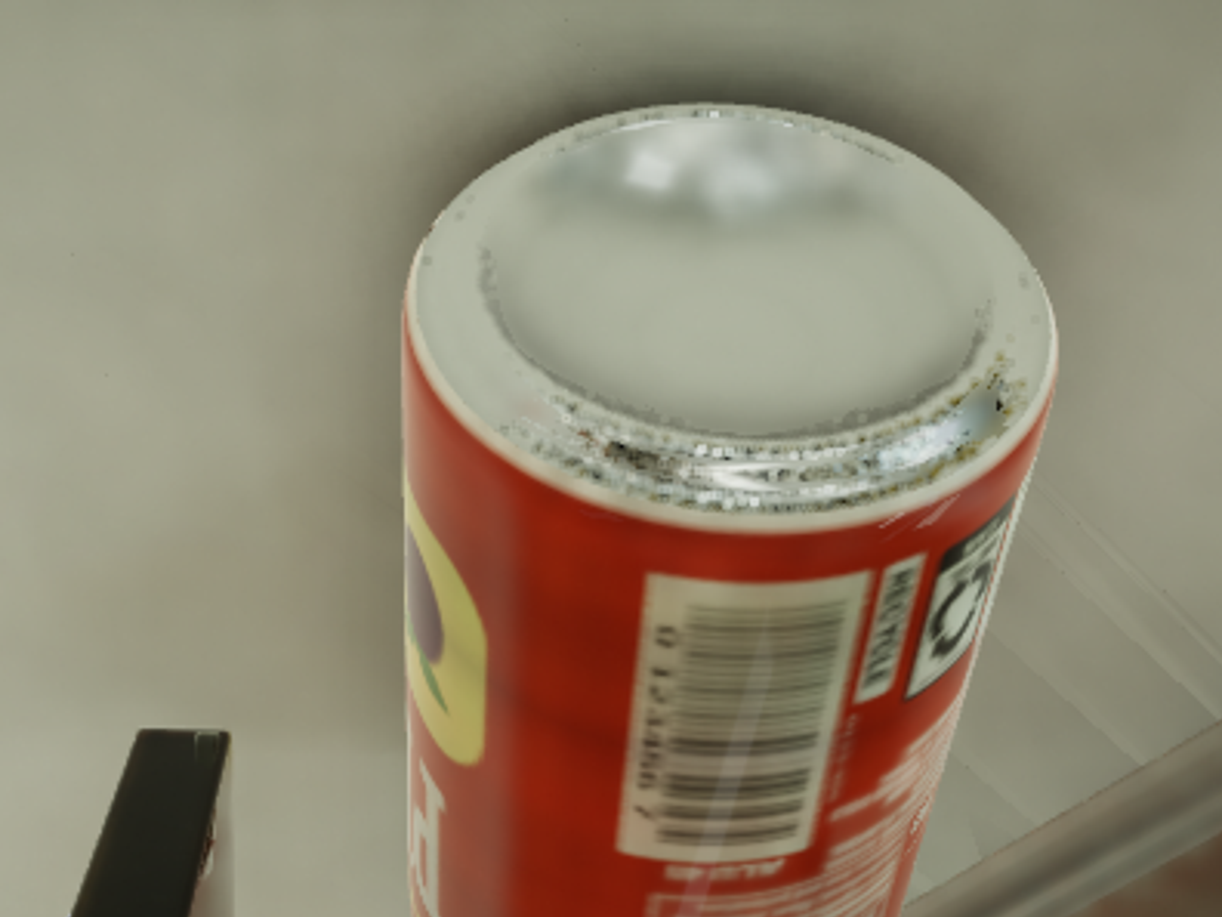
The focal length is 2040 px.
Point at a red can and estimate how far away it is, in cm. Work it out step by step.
Pixel: (850, 353)
Endpoints: (405, 623), (986, 623)
Apparent size = 986 - 405 = 581 px
Actual size ≈ 5.3 cm
Distance from the camera = focal length * actual size / apparent size = 2040 * 5.3 / 581 = 18.6 cm
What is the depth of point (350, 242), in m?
0.207
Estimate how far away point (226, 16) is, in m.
0.188
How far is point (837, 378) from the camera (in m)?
0.175
